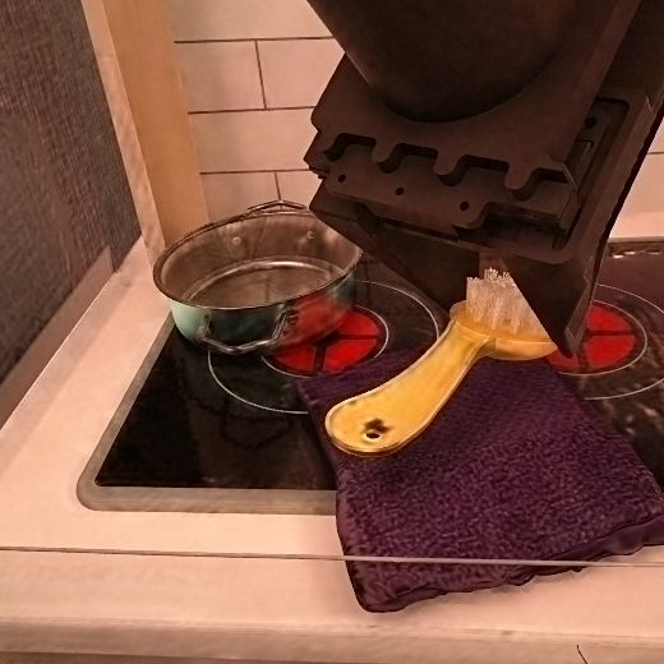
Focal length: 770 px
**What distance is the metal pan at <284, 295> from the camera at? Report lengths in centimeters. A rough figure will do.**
39cm

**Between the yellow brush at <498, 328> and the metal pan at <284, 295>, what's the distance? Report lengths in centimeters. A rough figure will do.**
16cm

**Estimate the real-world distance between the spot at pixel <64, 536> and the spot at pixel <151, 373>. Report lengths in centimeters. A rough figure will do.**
9cm

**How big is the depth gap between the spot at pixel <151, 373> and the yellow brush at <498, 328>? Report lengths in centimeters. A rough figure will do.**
10cm

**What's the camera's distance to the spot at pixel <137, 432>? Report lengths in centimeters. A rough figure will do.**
32cm

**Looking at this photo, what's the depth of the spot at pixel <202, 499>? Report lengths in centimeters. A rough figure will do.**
28cm

